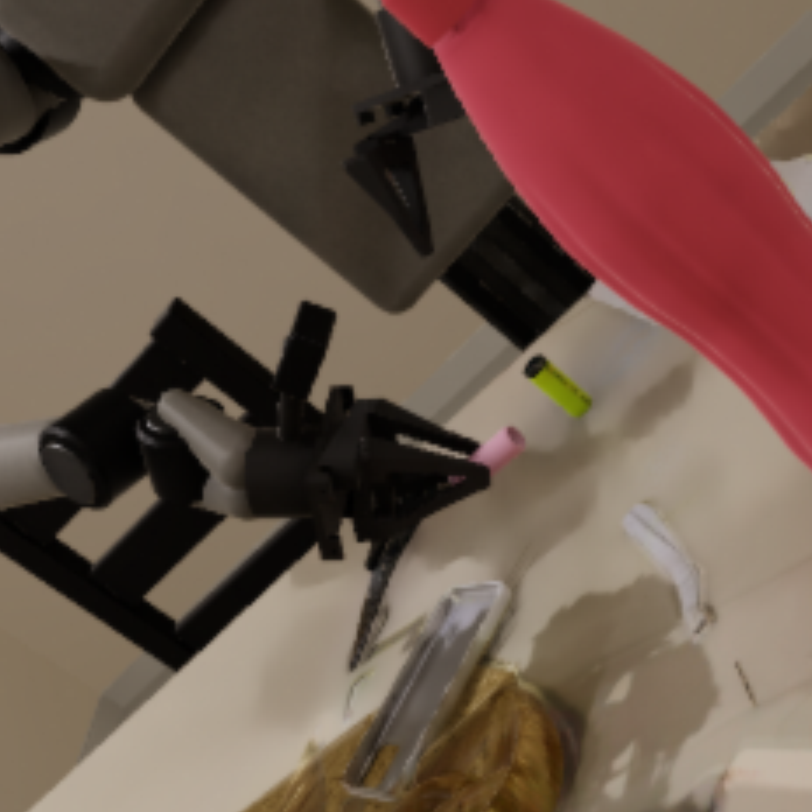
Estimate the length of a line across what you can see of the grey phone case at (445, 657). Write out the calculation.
Real size ≈ 15.3 cm
Endpoints: (368, 797), (488, 581)
Apparent size = √((488 − 368)² + (797 − 581)²) = 247 px
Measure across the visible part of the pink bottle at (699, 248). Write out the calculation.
Real size ≈ 7.3 cm
Endpoints: (637, 311), (776, 172)
Apparent size = √((776 − 637)² + (311 − 172)²) = 197 px
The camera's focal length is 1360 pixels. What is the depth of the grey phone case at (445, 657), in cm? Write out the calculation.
Depth = focal length × real size / apparent size = 1360 × 15.3 / 247 = 84.2 cm
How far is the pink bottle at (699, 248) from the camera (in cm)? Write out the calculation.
Depth = focal length × real size / apparent size = 1360 × 7.3 / 197 = 50.4 cm
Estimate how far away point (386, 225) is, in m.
1.087
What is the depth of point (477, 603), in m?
0.843
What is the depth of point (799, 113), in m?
0.907
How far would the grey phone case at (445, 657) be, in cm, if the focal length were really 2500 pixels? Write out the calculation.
Depth = focal length × real size / apparent size = 2500 × 15.3 / 247 = 154.9 cm
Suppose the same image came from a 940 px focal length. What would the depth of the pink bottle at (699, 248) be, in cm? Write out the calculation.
Depth = focal length × real size / apparent size = 940 × 7.3 / 197 = 34.8 cm
